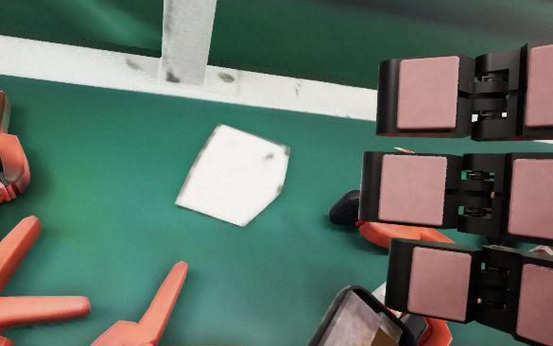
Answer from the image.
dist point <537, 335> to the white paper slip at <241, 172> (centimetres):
19
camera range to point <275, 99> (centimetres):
33
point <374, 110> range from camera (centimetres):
35
